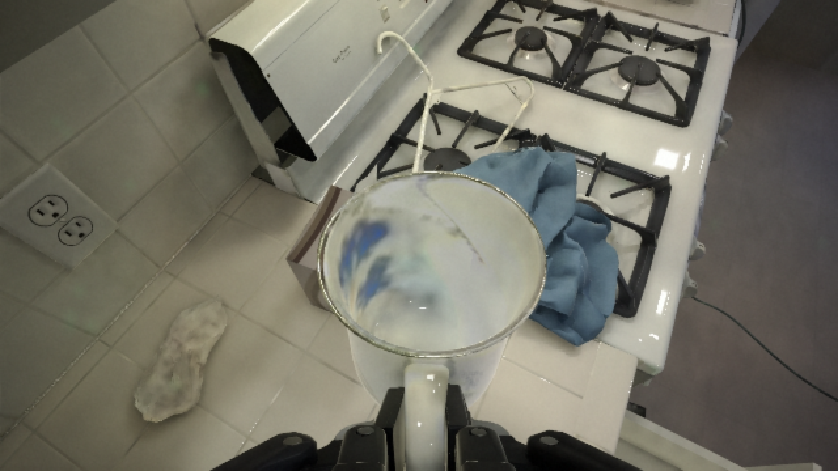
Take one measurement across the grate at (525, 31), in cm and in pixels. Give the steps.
Physical span ≈ 22.4 cm
Opposite edges: (482, 18), (583, 49)
Span in the image = √((583 − 482)² + (49 − 18)²) = 106 px
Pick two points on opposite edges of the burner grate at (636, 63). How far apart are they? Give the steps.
Physical span ≈ 22.9 cm
Opposite edges: (584, 47), (701, 84)
Span in the image = √((701 − 584)² + (84 − 47)²) = 123 px
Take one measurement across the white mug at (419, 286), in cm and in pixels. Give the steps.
Physical span ≈ 10.7 cm
Opposite edges: (364, 387), (479, 179)
Span in the image = √((479 − 364)² + (387 − 179)²) = 238 px
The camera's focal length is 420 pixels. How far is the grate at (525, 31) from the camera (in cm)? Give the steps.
Distance from the camera = focal length × physical span ÷ span in the image = 420 × 22.4 ÷ 106 = 88.8 cm
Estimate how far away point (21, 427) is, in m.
0.482
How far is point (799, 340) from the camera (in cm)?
148.1
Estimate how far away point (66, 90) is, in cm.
39.0
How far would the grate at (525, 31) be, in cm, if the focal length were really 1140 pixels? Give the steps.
Distance from the camera = focal length × physical span ÷ span in the image = 1140 × 22.4 ÷ 106 = 240.9 cm
